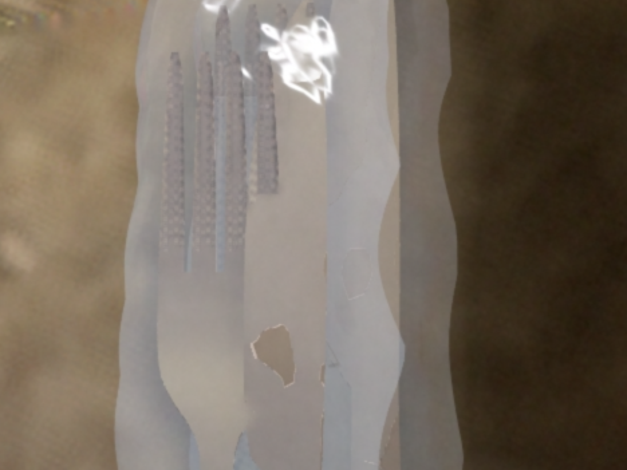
Give me the range from the camera to point (559, 79). Answer: about 28.9cm
What's the distance from my viewpoint to point (129, 35)? Answer: about 29.3cm
I'd like to know the distance between point (64, 390) and point (66, 347). Answer: about 0.8cm
From this vantage point, how far off is point (462, 210)? Answer: about 28.2cm
I'd like the distance from the camera to point (473, 174). Answer: about 28.4cm
Range to point (66, 347)? Answer: about 27.6cm
How far is point (549, 154) from where the picture was taken? Answer: about 28.5cm
